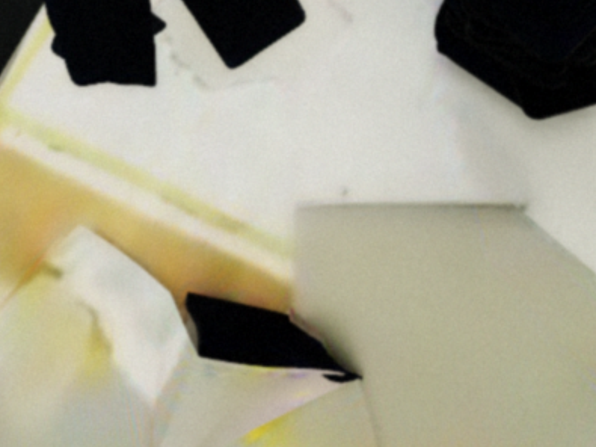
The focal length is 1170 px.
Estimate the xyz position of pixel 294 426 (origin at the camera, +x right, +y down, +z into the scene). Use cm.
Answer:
(-0.3, 20.8, 120.9)

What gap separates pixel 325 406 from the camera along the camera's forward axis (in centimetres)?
121.9

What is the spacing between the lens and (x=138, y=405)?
47.50 inches

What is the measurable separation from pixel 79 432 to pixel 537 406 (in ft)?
1.56

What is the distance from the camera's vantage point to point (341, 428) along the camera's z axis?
1.22 m

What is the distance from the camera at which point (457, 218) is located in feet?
4.22

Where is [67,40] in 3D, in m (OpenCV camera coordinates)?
(-0.264, -0.210, 1.332)

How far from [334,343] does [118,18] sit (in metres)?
0.45

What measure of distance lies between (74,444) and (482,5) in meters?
0.62

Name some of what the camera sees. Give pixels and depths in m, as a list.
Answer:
- pale card [439, 329]: 1.254 m

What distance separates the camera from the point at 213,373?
1.17 metres

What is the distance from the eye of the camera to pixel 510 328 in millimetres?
1255

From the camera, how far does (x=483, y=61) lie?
1301mm

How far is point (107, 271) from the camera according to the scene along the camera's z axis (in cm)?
125.8
